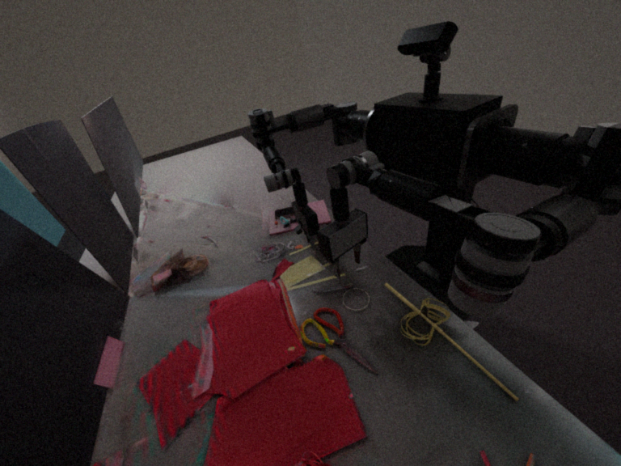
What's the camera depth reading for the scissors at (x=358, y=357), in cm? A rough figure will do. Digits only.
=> 63
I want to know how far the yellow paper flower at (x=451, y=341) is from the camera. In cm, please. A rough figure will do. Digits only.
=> 61
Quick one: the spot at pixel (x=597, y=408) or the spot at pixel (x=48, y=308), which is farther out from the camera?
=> spot at pixel (x=597, y=408)
